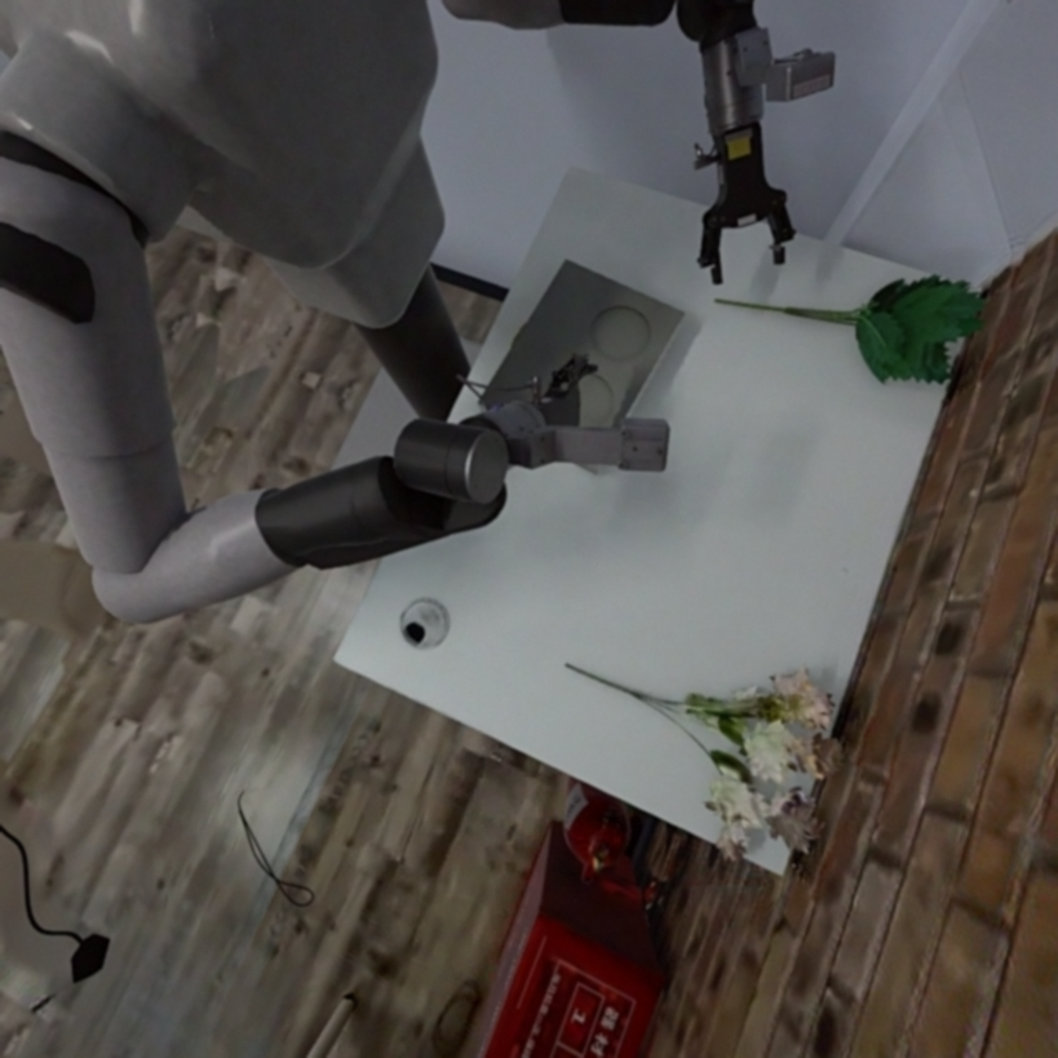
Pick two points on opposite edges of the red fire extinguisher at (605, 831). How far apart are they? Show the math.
True size ≈ 12.4 cm
Edge pixels: (563, 828), (629, 833)
Size in pixels = √((629 − 563)² + (833 − 828)²) = 66 px
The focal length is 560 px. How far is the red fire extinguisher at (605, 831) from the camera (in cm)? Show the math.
Depth = focal length × true size ÷ size in pixels = 560 × 12.4 ÷ 66 = 105.2 cm
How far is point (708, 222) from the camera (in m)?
0.641
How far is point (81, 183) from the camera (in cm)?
32.3
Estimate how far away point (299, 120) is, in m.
0.380
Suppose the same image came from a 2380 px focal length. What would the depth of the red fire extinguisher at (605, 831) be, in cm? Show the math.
Depth = focal length × true size ÷ size in pixels = 2380 × 12.4 ÷ 66 = 447.2 cm
